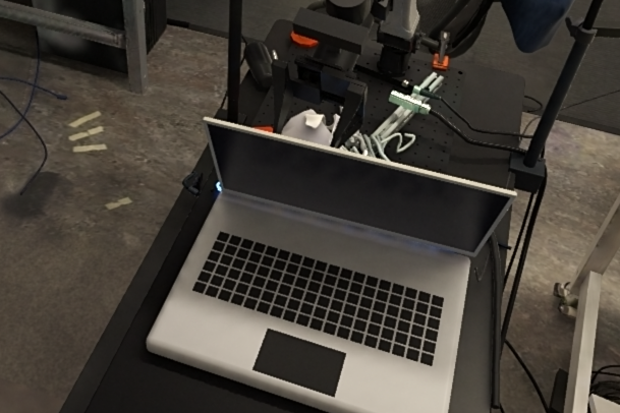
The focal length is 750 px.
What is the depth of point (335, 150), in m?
0.939
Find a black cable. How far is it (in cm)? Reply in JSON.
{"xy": [494, 145], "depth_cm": 142.5}
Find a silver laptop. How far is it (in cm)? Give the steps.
Position in the image: (262, 290)
Opposite edges: (192, 247), (462, 316)
Size in the image = sqrt((462 - 192)^2 + (316 - 247)^2) = 279 px
Real size ≈ 39.5 cm
Depth = focal length * real size / size in the image = 750 * 39.5 / 279 = 106.2 cm
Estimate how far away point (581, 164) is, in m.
2.515
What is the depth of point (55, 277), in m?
2.068
